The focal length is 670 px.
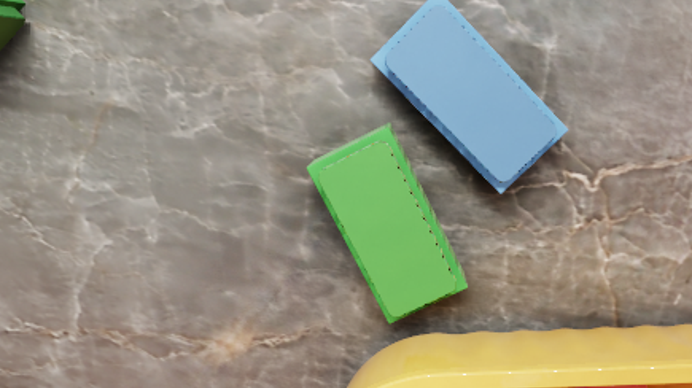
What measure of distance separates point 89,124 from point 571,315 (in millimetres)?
195

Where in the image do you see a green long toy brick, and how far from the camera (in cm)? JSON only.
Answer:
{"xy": [404, 272], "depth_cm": 23.3}

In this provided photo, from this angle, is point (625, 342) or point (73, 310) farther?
point (73, 310)

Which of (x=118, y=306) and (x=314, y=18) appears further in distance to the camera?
(x=118, y=306)

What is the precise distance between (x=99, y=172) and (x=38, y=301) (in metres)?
0.058

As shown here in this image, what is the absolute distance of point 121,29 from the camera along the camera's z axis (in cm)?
25.1

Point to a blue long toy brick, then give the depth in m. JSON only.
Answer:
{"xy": [457, 80], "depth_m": 0.219}

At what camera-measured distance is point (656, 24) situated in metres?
0.233

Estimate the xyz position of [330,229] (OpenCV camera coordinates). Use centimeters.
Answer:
(-0.6, 1.4, 25.7)

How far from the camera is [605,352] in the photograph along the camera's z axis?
0.215m

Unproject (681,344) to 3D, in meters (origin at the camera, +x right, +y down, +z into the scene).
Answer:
(0.113, 0.051, 0.217)

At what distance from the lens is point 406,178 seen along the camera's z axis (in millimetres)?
232

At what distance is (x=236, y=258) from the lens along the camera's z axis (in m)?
0.263

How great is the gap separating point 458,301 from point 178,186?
115 millimetres

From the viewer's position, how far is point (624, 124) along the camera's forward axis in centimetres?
24.0

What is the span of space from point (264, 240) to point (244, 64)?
0.066 metres

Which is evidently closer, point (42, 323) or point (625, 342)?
point (625, 342)

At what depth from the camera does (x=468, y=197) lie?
250 mm

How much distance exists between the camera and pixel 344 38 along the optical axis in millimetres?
244
